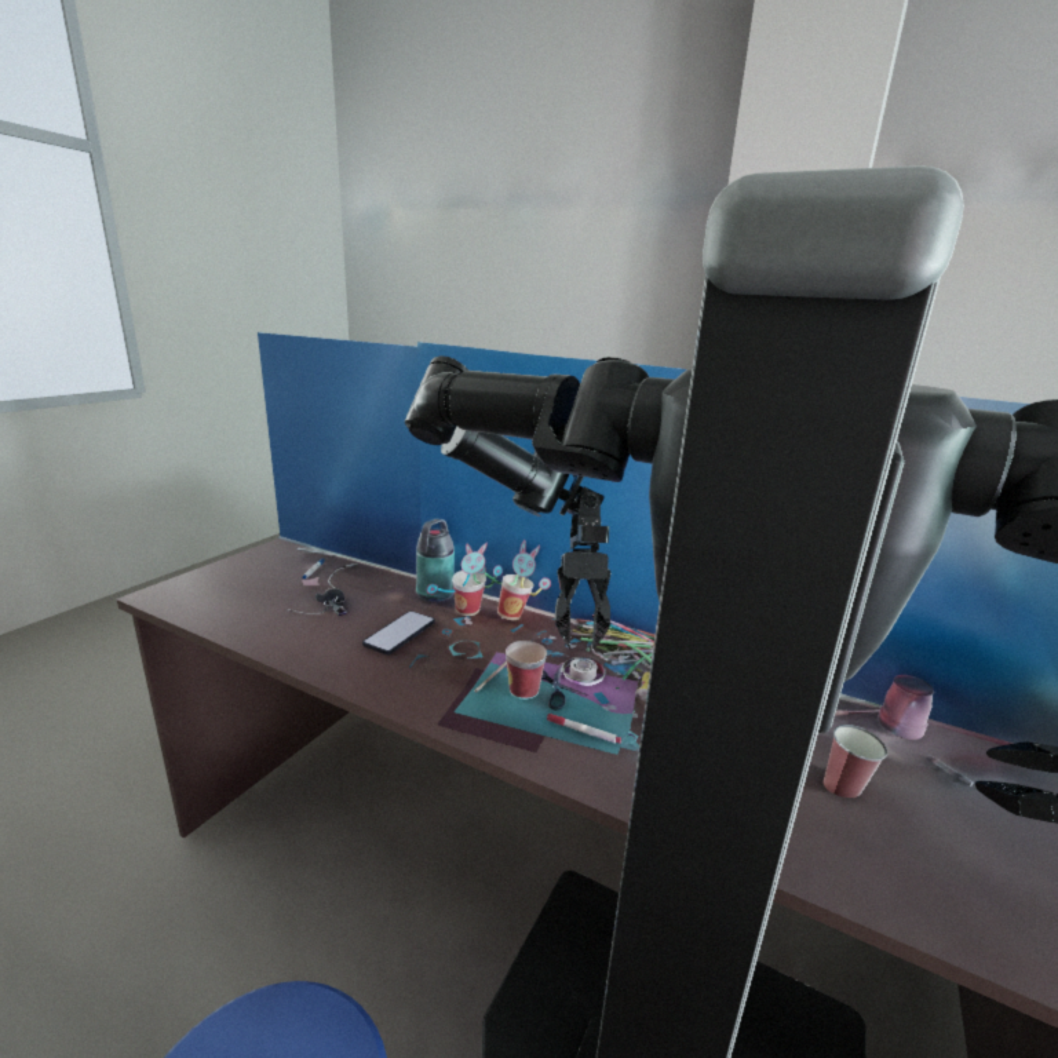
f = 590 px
Out of the pinkish red container seen at x=912, y=704 and the cup seen at x=513, y=591, the one further from the camera is the cup.
The maximum extent of the pinkish red container seen at x=912, y=704 is roughly 4 inches.
Of the phone and the teal paper sheet seen at x=489, y=718, the more distant from the viewpoint is the phone.
